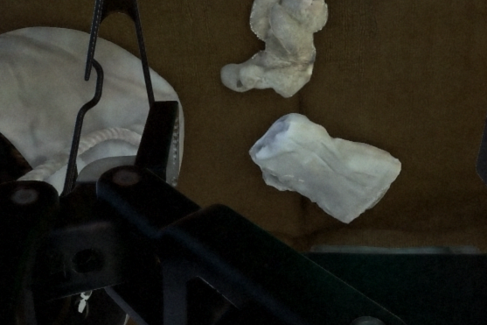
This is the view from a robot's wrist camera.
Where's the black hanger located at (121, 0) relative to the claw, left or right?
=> The answer is left.
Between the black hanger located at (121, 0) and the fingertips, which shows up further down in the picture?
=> In the picture, the fingertips appear further down.
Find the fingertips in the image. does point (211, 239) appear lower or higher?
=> Point (211, 239) is lower in the image.
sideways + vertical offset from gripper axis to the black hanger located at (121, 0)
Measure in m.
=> Go 0.13m to the left and 0.07m down.
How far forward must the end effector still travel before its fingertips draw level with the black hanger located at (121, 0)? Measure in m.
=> 0.40m from the fingertips.
